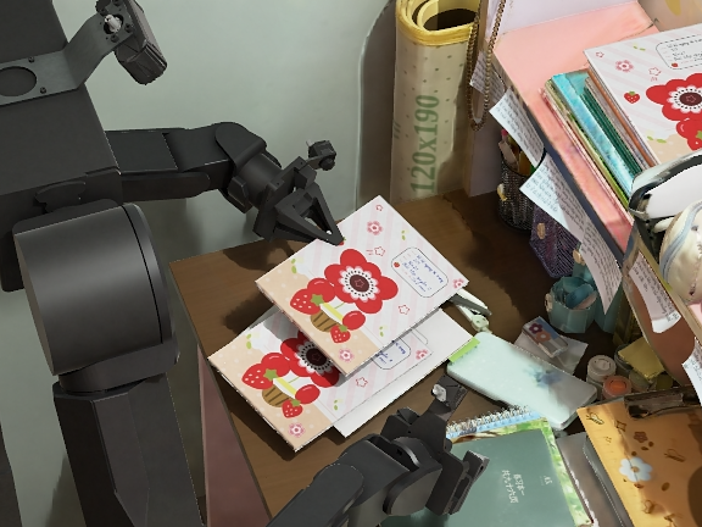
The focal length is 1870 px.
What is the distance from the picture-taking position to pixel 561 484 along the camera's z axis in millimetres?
2069

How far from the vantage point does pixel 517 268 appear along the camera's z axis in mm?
2370

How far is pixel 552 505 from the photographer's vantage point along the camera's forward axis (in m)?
2.051

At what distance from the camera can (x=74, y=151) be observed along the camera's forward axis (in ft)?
5.137

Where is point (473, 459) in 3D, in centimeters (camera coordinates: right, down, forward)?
(12.7, 20.3, 193.8)

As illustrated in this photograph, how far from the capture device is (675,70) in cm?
207.8

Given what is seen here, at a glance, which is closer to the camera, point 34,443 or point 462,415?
point 462,415

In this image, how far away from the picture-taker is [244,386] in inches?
85.45

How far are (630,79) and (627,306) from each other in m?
0.301

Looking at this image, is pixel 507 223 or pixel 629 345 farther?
pixel 507 223

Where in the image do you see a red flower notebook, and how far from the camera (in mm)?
(379, 259), 2244 mm

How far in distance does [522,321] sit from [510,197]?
0.174m

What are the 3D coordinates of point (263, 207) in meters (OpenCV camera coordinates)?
(-0.105, -0.067, 2.242)

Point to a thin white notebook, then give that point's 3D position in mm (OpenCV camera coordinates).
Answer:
[433, 326], at (99, 76, 2252)

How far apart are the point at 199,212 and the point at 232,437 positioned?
0.333 m

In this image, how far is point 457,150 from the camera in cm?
242.4

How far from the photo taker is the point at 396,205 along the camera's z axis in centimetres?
244.2

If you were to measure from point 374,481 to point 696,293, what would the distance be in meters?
0.373

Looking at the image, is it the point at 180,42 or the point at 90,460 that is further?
the point at 180,42

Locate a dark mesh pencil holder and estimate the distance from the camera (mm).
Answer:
[503,216], 2430 mm
